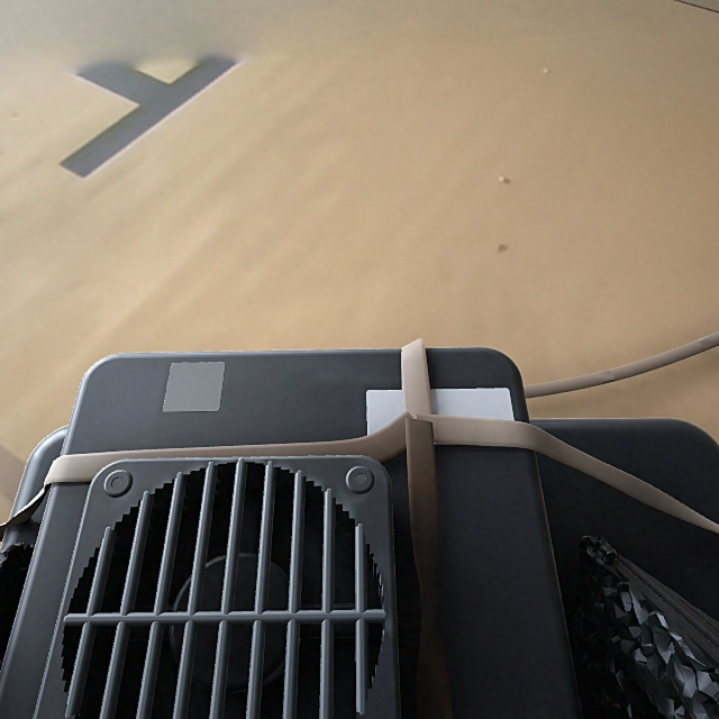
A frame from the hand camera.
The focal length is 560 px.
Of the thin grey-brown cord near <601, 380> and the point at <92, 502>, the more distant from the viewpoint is the thin grey-brown cord near <601, 380>.
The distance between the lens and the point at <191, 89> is 24.2 centimetres.
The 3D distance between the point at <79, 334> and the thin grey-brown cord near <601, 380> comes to 15.9 centimetres.
